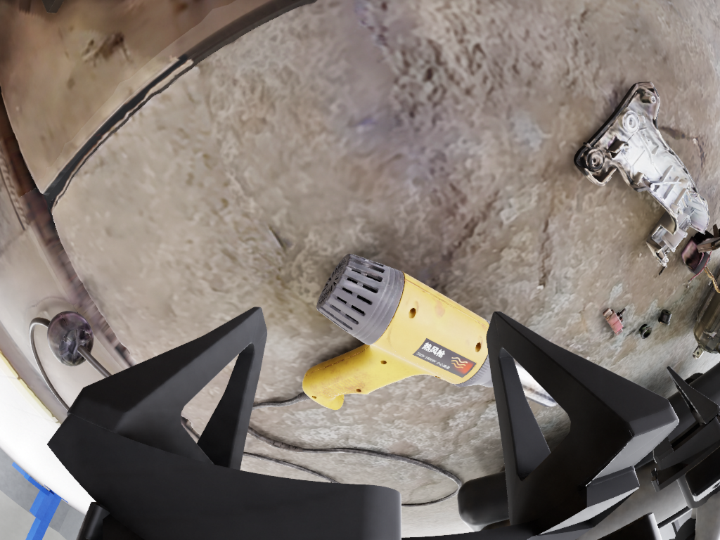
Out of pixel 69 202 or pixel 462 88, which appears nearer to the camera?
pixel 462 88

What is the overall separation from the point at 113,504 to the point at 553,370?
10.1 cm

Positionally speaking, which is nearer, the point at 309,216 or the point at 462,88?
the point at 462,88

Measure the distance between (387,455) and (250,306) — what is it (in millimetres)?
280

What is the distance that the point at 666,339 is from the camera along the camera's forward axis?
266 millimetres

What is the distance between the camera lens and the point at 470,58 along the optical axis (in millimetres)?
163

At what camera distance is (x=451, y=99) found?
0.18m

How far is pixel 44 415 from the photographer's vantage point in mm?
460

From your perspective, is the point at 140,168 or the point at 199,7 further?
the point at 140,168

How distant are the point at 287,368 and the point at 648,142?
38.7 centimetres

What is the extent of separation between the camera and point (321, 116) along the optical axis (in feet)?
0.62

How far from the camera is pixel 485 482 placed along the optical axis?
31.7 cm

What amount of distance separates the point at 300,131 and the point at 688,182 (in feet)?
1.03

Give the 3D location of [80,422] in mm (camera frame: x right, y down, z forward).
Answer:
(-56, 31, 41)

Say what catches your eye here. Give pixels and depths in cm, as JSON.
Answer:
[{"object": "grey power cord", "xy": [284, 445], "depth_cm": 38.2}, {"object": "yellow heat gun", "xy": [400, 334], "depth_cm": 20.0}, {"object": "silver housing", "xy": [640, 150], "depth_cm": 16.4}, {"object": "dark grey cable", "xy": [31, 328], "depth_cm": 27.8}]

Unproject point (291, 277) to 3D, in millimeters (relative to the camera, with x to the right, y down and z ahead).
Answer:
(-56, 6, 254)

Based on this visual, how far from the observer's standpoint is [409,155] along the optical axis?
0.20 meters

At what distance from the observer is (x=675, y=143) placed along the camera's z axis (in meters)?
0.16
